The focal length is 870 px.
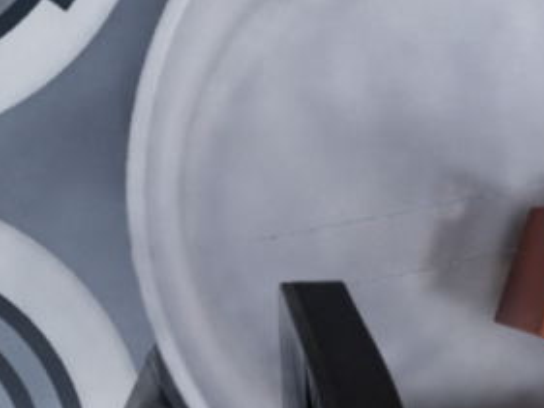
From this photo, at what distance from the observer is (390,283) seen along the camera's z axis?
0.602 ft

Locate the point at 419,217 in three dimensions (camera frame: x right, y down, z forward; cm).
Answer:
(3.0, 0.3, 18.4)

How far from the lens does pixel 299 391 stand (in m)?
0.08

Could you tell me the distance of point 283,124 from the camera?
0.18 meters

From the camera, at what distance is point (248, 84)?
0.18m

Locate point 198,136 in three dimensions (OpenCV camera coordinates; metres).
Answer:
(-0.015, -0.014, 0.178)

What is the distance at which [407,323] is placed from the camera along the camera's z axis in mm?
184

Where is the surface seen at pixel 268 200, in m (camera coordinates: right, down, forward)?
(-0.001, -0.001, 0.182)

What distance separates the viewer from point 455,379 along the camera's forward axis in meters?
0.18

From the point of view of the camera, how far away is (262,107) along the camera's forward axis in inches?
7.16

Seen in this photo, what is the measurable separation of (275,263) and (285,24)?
5.0cm

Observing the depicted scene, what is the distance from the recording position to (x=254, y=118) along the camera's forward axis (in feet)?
0.60

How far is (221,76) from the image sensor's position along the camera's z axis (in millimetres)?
178

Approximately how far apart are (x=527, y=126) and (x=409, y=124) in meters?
0.03

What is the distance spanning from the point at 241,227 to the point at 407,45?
5.1 cm
